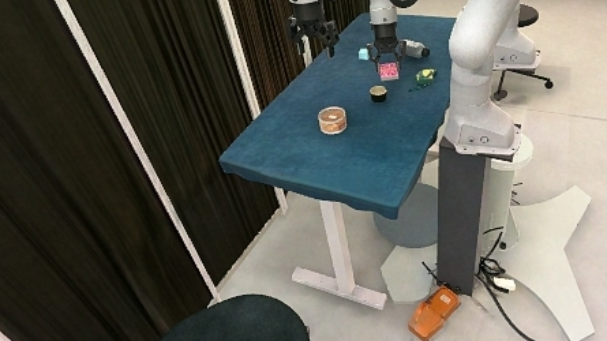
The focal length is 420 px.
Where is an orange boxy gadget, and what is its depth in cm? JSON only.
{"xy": [420, 326], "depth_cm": 154.0}
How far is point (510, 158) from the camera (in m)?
1.18
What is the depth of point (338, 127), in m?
1.36
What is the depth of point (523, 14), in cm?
259.2
